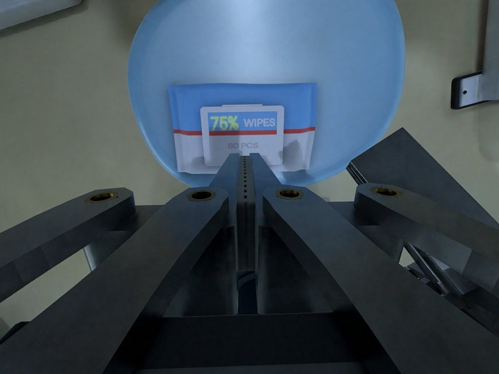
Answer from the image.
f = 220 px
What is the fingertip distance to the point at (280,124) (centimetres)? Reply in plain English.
The point at (280,124) is located 13.4 cm from the end effector's fingertips.
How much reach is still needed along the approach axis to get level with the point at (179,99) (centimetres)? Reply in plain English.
In the pointing direction, the distance still to close between the jaws and the point at (179,99) is 14.7 cm.
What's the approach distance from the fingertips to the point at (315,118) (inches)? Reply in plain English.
Moving straight along its axis, the tool tip reaches the level of the point at (315,118) after 6.4 in.
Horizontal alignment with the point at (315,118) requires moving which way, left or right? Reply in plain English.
Horizontally, the point at (315,118) is offset from the gripper to the right.
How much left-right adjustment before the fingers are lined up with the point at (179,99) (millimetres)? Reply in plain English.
Centering the tool tip on the point at (179,99) calls for a sideways translation of 67 mm to the left.
